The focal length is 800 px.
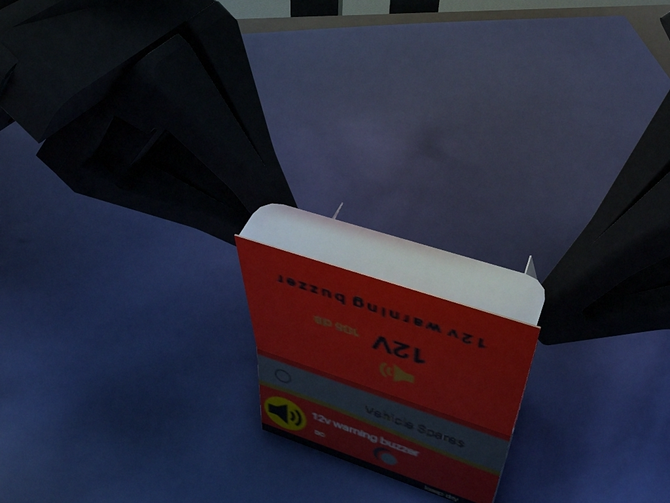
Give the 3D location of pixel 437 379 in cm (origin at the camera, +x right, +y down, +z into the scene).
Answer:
(2.8, 3.5, 21.6)

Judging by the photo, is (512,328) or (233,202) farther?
(233,202)

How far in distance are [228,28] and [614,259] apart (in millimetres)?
128

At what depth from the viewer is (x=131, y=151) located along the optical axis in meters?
0.248

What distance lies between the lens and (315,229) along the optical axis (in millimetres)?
205

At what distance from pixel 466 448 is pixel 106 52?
14.9 centimetres

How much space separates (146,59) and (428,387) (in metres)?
0.117

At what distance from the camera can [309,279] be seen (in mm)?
206

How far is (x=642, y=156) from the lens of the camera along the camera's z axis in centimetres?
20.5

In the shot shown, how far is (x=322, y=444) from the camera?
0.861 ft

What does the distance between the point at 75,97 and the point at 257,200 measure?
2.56 inches

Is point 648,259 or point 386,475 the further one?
point 386,475

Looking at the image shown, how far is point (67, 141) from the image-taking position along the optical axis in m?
0.245

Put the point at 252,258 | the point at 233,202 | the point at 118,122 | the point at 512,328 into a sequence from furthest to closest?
the point at 233,202 > the point at 118,122 > the point at 252,258 > the point at 512,328

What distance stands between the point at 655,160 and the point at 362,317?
0.084 metres

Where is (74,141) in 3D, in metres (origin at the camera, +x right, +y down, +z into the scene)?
(-0.079, -0.033, 0.243)

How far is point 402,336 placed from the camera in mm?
208

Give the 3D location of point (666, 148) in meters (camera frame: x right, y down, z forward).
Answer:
(0.082, -0.026, 0.199)

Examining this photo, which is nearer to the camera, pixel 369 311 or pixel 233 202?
pixel 369 311

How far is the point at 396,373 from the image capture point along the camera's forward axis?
22.2 centimetres

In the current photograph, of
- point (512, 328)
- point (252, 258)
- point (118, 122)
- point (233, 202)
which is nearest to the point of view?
point (512, 328)

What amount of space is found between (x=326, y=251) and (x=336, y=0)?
59.8 centimetres

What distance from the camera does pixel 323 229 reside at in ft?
0.672
